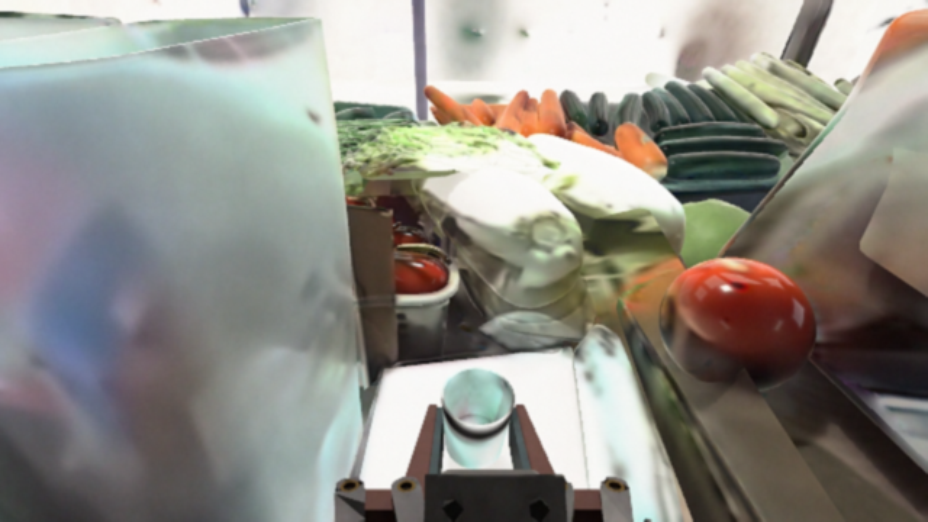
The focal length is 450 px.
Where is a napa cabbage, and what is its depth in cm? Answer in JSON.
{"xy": [543, 258], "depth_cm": 28.2}
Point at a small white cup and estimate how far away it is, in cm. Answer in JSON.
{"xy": [487, 419], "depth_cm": 22.8}
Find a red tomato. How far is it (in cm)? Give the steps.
Location: (730, 293)
Opposite edges: (729, 378), (748, 259)
Span in the image = sqrt((748 - 729)^2 + (378 - 259)^2) = 121 px
Real span ≈ 5.3 cm
Distance from the camera = focal length * real span / span in the image = 450 * 5.3 / 121 = 19.7 cm
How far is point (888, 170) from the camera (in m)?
0.162
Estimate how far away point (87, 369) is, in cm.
10.0
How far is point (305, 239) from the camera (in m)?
0.179
